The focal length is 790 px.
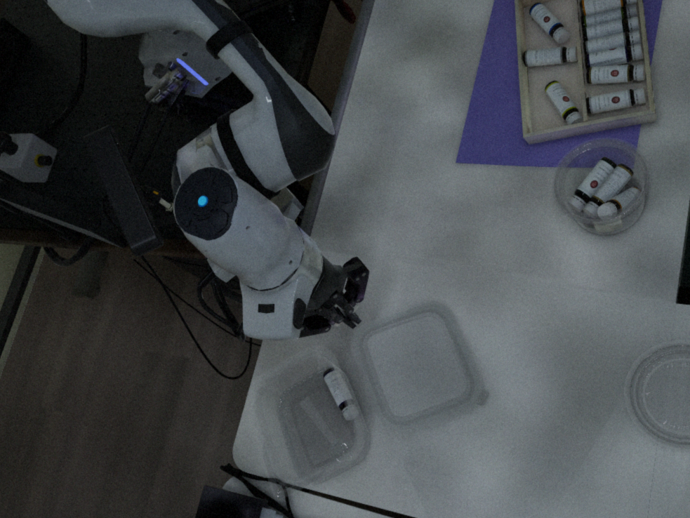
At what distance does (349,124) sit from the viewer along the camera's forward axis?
132.4cm

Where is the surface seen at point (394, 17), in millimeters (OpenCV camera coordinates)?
(86, -419, 1365)

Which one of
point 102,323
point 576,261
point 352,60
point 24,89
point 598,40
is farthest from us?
point 102,323

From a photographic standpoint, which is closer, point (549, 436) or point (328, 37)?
point (549, 436)

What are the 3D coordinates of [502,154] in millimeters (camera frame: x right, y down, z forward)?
(235, -156, 1178)

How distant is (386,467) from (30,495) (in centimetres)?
157.6

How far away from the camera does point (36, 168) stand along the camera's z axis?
153.4 centimetres

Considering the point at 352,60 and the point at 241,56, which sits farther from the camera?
the point at 352,60

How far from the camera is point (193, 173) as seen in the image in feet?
2.533

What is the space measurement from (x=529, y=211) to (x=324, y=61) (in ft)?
4.569

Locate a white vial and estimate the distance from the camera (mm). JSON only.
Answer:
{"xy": [620, 55], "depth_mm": 1126}

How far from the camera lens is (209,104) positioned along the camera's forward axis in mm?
1395

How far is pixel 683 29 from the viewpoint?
112.6cm

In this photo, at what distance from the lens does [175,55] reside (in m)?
1.330

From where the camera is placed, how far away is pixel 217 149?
81.9 cm

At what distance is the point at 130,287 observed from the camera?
94.06 inches

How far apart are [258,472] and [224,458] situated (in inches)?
35.88

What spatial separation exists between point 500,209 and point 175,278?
4.548 feet
